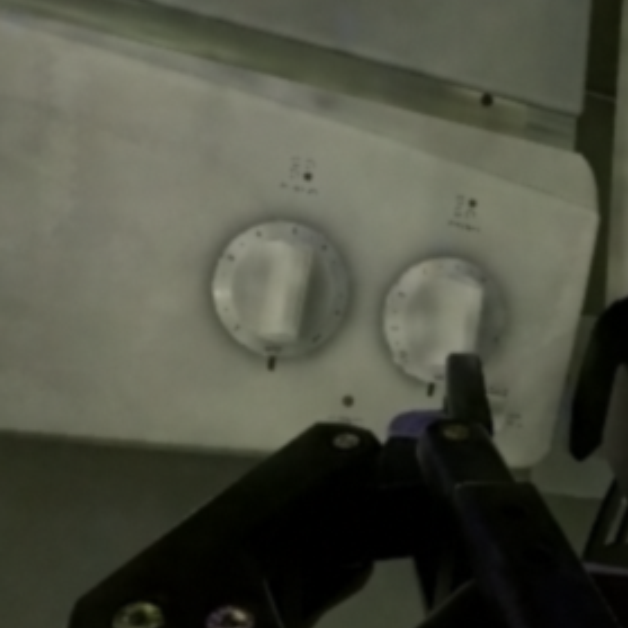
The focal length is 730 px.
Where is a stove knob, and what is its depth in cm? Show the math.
Position in the image: (446, 304)
Edge pixels: (385, 343), (499, 293)
Size in the image = √((499 - 385)² + (343 - 293)²) = 124 px
Actual size ≈ 5.6 cm
Depth = focal length · actual size / size in the image = 730 · 5.6 / 124 = 33.0 cm
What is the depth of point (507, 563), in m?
0.08
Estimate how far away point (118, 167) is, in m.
0.28
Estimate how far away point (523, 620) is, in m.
0.08
